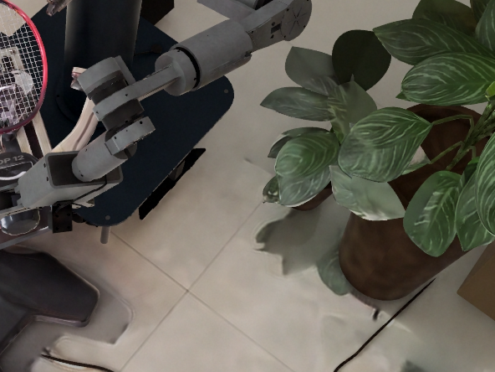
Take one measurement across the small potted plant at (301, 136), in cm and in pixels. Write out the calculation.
True size ≈ 47.2 cm
Edge pixels: (267, 202), (360, 29)
Apparent size = sqrt((360 - 267)^2 + (202 - 29)^2) = 196 px
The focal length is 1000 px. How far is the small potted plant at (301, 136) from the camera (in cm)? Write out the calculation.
Depth = focal length * true size / apparent size = 1000 * 47.2 / 196 = 240.8 cm
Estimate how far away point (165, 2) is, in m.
2.779
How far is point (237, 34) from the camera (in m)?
1.161
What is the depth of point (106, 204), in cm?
226.5
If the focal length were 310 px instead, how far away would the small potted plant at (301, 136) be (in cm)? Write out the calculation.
Depth = focal length * true size / apparent size = 310 * 47.2 / 196 = 74.7 cm
